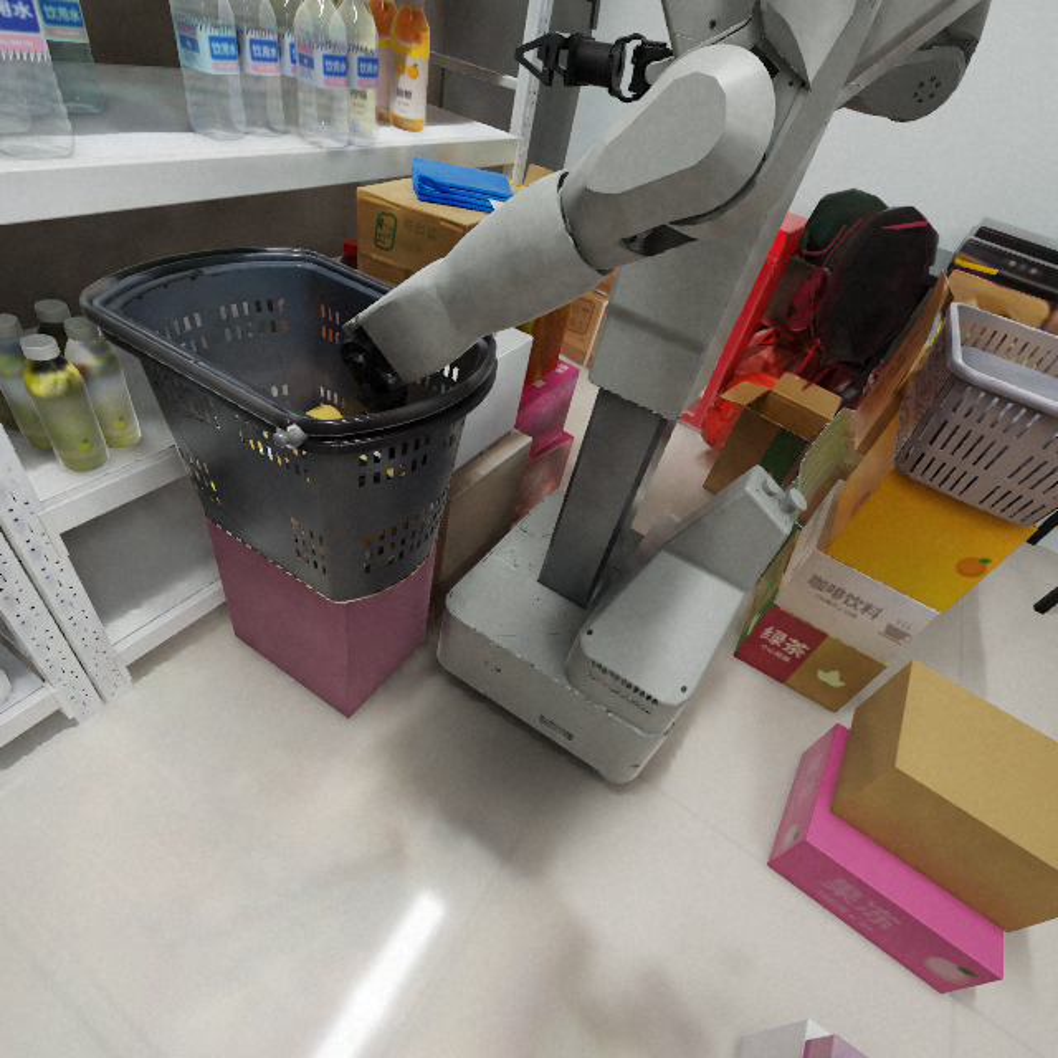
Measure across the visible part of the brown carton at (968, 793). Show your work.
Real size: about 34.0 cm
Edge pixels: (917, 871), (1019, 719)
Size in the image = sqrt((1019 - 917)^2 + (871 - 719)^2) = 183 px
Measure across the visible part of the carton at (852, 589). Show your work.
Real size: about 37.2 cm
Edge pixels: (800, 531), (903, 646)
Size in the image = sqrt((903 - 800)^2 + (646 - 531)^2) = 154 px
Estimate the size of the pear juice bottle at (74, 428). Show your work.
Real size: about 17.3 cm
Edge pixels: (43, 360), (93, 469)
Size in the image = sqrt((93 - 43)^2 + (469 - 360)^2) = 120 px
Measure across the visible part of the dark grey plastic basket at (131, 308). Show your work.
Real size: about 47.5 cm
Edge pixels: (208, 520), (335, 261)
Size in the image = sqrt((335 - 208)^2 + (520 - 261)^2) = 288 px
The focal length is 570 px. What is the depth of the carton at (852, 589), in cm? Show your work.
Distance = focal length * real size / size in the image = 570 * 37.2 / 154 = 137.7 cm
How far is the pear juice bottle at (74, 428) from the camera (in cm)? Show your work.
Distance = focal length * real size / size in the image = 570 * 17.3 / 120 = 82.2 cm
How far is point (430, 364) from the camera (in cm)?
63.0
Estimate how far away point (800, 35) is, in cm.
36.3
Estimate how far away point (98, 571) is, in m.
1.167
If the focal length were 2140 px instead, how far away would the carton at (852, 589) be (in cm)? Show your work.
Distance = focal length * real size / size in the image = 2140 * 37.2 / 154 = 516.9 cm
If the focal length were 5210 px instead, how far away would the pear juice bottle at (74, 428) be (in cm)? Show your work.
Distance = focal length * real size / size in the image = 5210 * 17.3 / 120 = 751.1 cm
